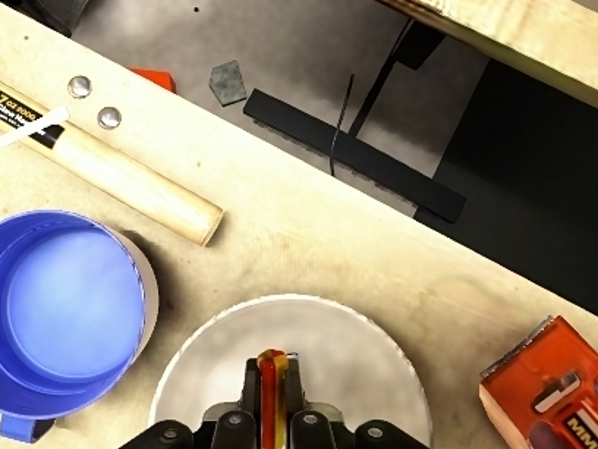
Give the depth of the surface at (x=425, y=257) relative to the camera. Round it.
around 28 centimeters

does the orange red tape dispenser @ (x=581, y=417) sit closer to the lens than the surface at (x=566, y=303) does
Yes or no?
yes

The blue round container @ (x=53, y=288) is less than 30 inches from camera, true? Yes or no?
yes

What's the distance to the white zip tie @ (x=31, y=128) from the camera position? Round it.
around 21 centimeters

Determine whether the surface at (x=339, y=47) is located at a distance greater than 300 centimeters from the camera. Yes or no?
no

